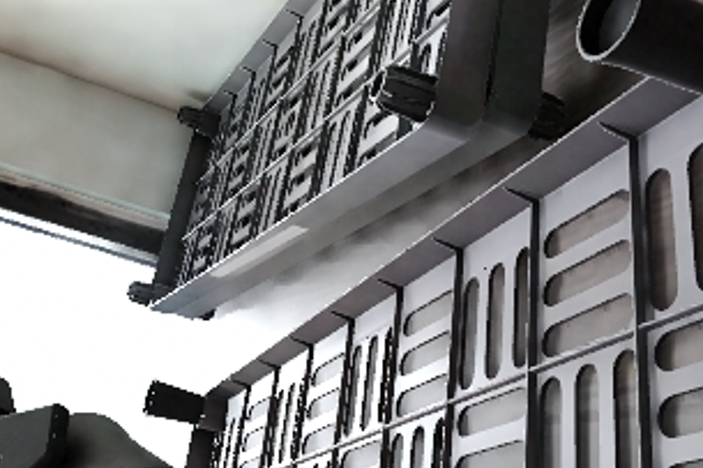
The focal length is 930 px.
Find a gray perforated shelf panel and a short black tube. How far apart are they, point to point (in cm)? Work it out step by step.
Gray perforated shelf panel: pixel (455, 252), depth: about 42.1 cm
Short black tube: pixel (178, 402), depth: about 67.8 cm
Difference across the image: about 20.6 cm
Depth difference = 67.8 - 42.1 = 25.7 cm
Straight-line distance = sqrt(difference across the image^2 + depth difference^2) = sqrt(20.6^2 + 25.7^2) = 32.9 cm
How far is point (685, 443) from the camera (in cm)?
25.6
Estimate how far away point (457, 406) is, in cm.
37.8
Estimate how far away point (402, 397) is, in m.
0.432
